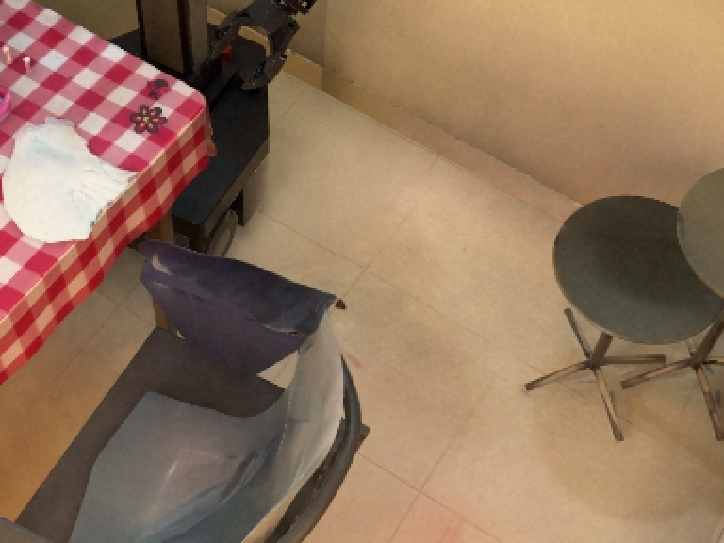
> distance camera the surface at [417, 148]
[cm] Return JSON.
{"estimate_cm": 338}
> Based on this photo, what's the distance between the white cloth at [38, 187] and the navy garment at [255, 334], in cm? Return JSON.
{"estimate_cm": 50}
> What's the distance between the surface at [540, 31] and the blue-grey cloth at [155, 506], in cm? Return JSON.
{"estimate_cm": 142}
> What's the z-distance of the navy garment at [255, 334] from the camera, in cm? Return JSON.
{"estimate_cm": 226}
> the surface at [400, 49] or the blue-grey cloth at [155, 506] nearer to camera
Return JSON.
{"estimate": "blue-grey cloth at [155, 506]"}
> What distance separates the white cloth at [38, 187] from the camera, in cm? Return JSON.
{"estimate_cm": 224}
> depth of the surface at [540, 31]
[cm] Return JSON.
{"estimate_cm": 283}
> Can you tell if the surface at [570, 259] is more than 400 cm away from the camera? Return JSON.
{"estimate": false}
